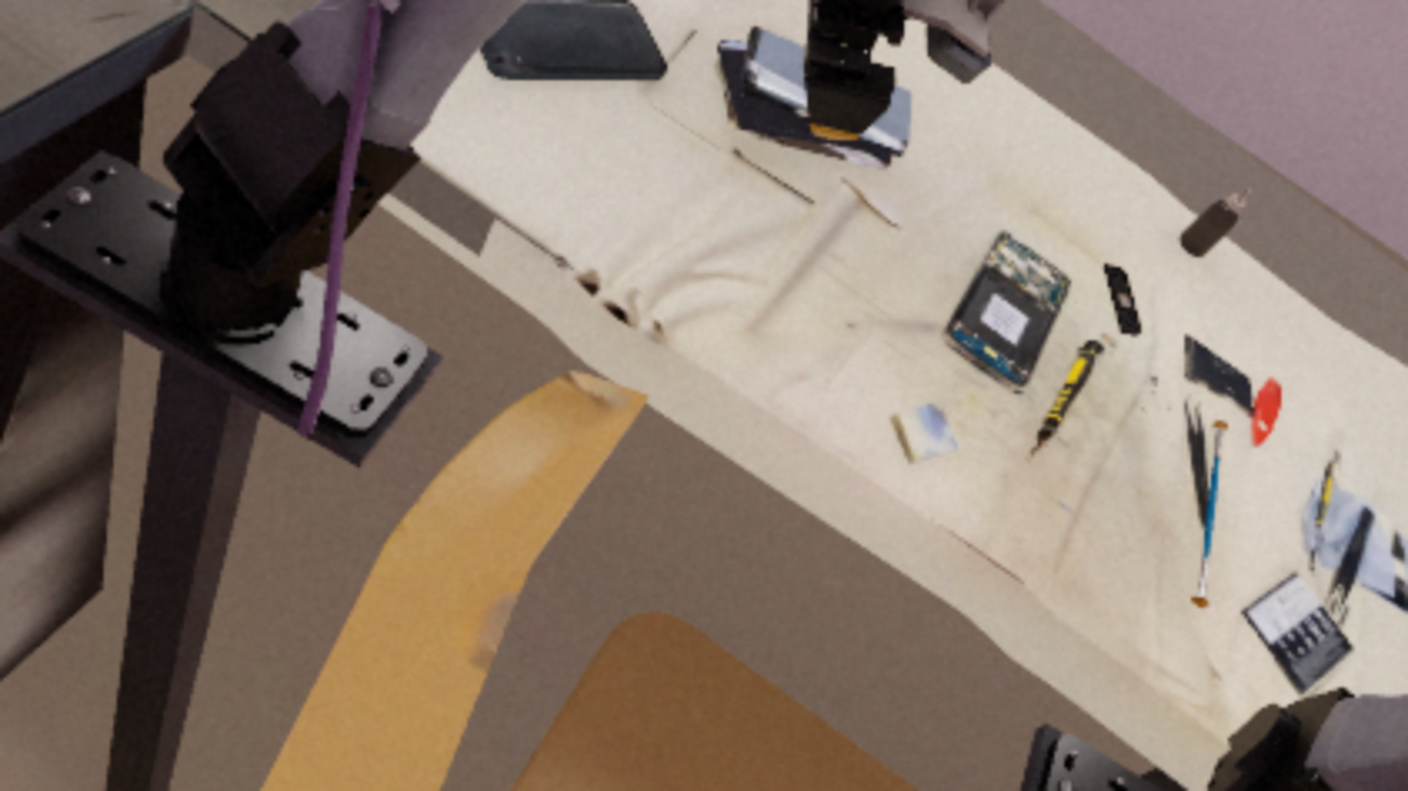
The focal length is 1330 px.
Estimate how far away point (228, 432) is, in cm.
76.5
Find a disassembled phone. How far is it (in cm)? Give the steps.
Pixel: (1015, 335)
Endpoints: (964, 289), (1050, 332)
Apparent span = sqrt((1050 - 964)**2 + (332 - 289)**2) = 96 px
Actual span ~ 7.4 cm
Depth = focal length * actual span / apparent span = 1330 * 7.4 / 96 = 102.5 cm
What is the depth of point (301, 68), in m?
0.600
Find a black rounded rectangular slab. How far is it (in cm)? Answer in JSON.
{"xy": [598, 51], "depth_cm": 92.3}
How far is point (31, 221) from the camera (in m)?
0.666
